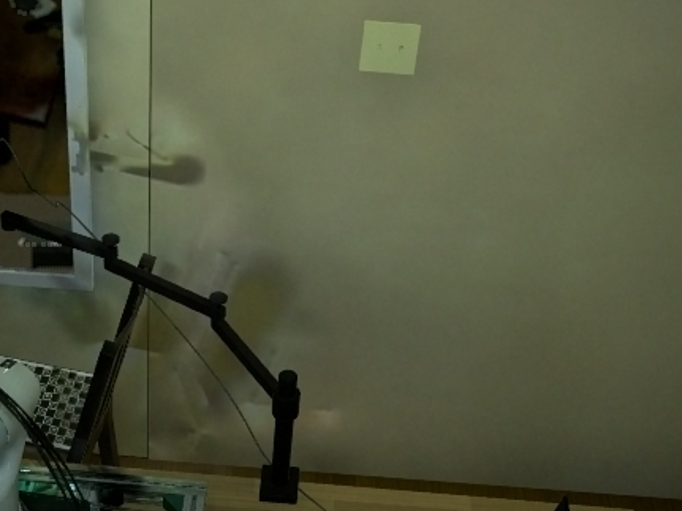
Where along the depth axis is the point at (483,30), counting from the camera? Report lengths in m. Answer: about 2.71 metres
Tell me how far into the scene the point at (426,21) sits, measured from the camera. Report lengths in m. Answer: about 2.70 metres
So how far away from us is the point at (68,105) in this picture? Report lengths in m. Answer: about 2.78 metres
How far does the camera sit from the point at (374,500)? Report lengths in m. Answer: about 2.40 metres
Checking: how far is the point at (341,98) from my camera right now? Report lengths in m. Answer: about 2.80 metres
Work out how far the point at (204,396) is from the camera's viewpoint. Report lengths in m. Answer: about 3.32 metres
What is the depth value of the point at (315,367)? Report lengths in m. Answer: about 3.26 metres
